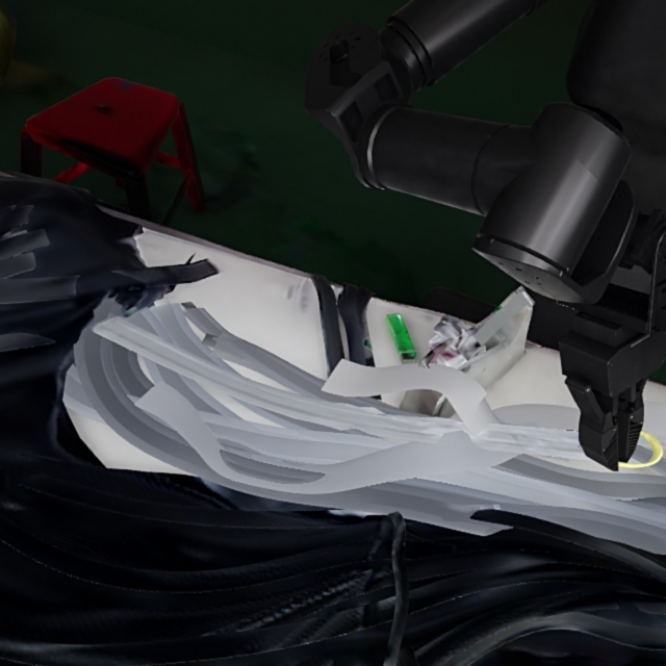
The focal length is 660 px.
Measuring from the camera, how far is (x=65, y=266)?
31.53 inches

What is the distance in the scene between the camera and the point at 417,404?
785 millimetres

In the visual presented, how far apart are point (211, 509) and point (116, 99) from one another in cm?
132.5

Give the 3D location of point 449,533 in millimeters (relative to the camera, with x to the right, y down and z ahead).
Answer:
(122, 210, 689)

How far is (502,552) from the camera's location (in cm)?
63.6

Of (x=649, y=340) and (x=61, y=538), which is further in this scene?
(x=61, y=538)

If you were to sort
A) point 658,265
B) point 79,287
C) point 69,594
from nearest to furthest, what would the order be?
1. point 658,265
2. point 69,594
3. point 79,287

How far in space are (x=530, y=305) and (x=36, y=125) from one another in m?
1.280

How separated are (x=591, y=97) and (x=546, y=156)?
0.354 meters

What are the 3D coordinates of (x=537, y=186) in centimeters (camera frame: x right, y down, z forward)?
(14.6, -10.4, 46.8)

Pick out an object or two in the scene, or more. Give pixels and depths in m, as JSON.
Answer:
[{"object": "red plastic stool", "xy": [114, 132], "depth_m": 1.583}, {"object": "translucent grey strips", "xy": [326, 410], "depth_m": 0.726}, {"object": "black straps", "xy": [355, 315], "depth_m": 0.900}, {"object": "green lighter", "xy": [399, 339], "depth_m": 0.886}]

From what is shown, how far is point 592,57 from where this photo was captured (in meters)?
0.731

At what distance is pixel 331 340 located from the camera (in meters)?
0.865

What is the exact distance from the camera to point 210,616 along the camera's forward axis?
1.963ft

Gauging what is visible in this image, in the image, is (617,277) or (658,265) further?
(617,277)

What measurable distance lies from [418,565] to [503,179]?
14.28 inches

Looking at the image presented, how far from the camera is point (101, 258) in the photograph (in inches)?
33.67

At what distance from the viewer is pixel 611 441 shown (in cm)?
62.5
